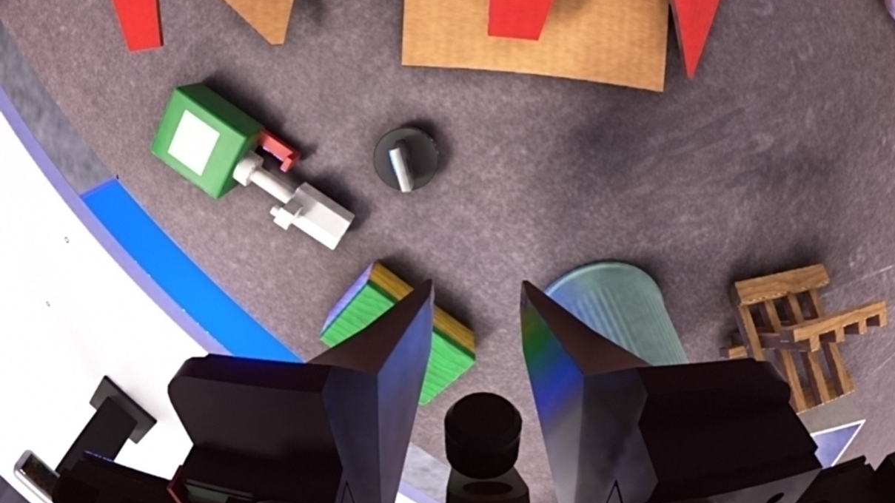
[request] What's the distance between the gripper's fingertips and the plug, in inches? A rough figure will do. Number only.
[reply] 3
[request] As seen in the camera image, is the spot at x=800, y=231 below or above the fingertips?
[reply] above
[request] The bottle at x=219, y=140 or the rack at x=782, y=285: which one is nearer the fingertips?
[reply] bottle
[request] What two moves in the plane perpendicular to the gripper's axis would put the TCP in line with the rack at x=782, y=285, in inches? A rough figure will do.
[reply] 8 to the right, 2 down
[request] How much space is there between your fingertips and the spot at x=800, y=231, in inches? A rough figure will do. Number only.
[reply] 9
